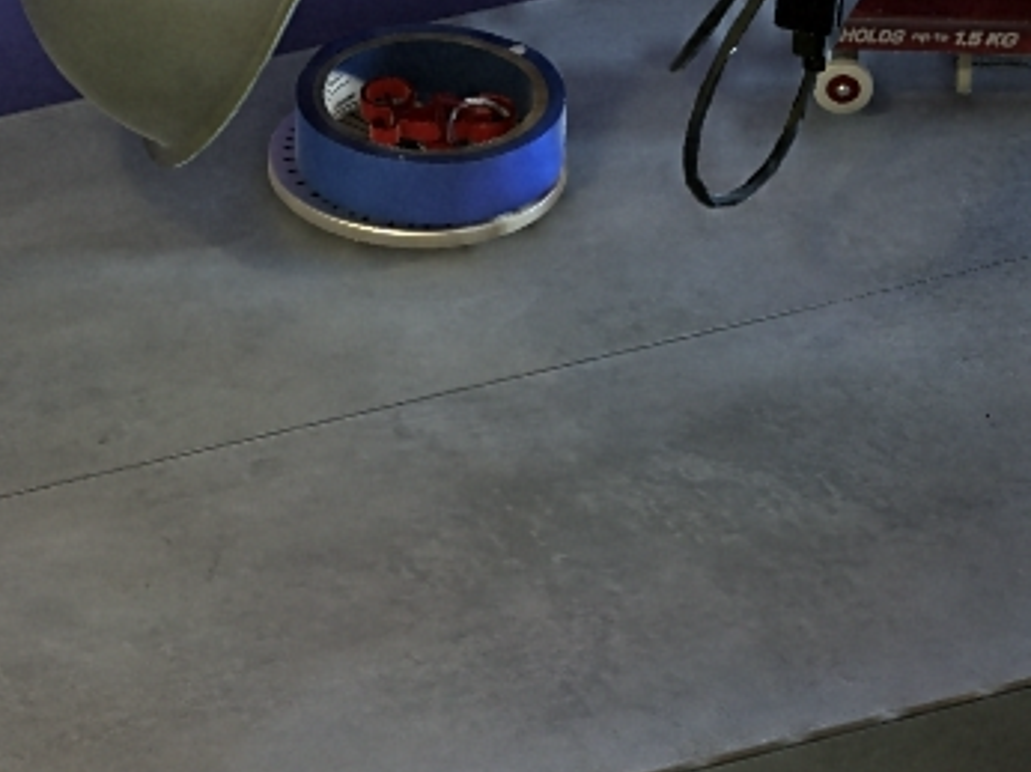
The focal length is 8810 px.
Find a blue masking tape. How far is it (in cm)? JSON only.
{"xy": [540, 150], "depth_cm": 302.3}
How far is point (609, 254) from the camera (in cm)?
301.7
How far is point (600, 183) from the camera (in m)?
3.056
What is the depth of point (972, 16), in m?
3.066
